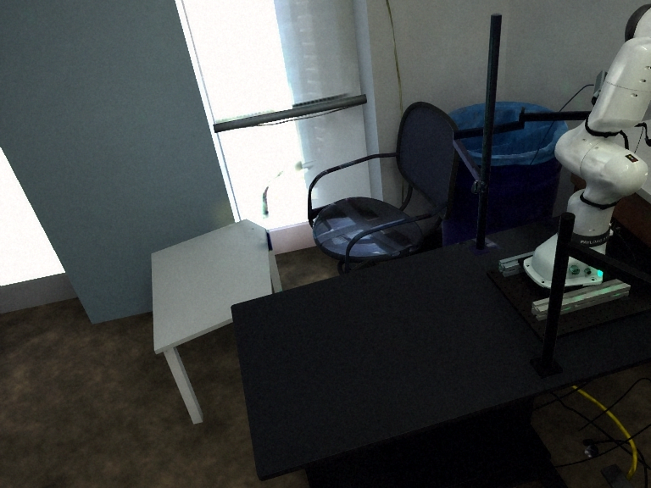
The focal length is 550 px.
| nearest to cam (the office chair near (x=423, y=136)|the point at (x=377, y=410)) | The point at (x=377, y=410) |
| distance camera to the point at (x=481, y=219) | 5.7 feet |
| straight-line distance the point at (x=433, y=483) to the point at (x=529, y=347) | 2.0 feet |
| which nearer the point at (x=529, y=347) or the point at (x=481, y=469) | The point at (x=529, y=347) |
| spatial distance the office chair near (x=423, y=136) to the point at (x=481, y=219) | 2.4 feet |
| lens-to-point at (x=263, y=337) distance | 5.3 feet |
